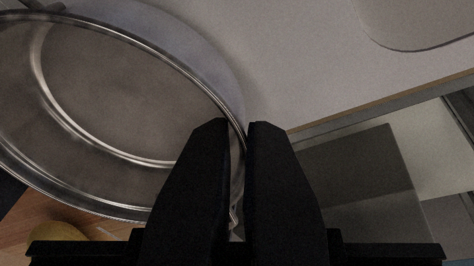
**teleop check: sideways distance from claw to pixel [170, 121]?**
Left 3.3 centimeters

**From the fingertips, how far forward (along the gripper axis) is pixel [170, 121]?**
Approx. 2.7 centimeters

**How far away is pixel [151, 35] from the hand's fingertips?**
Approx. 4.6 centimeters

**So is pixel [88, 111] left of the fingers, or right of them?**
Left

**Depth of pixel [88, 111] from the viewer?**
Approx. 12.9 centimeters

